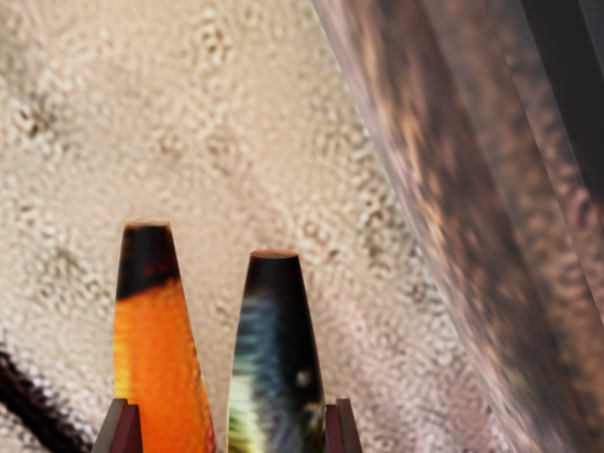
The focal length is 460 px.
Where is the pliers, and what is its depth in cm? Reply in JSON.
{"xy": [286, 411], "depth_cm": 11.0}
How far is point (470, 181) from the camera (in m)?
0.08
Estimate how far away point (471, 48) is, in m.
0.07
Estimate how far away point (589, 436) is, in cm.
8.9
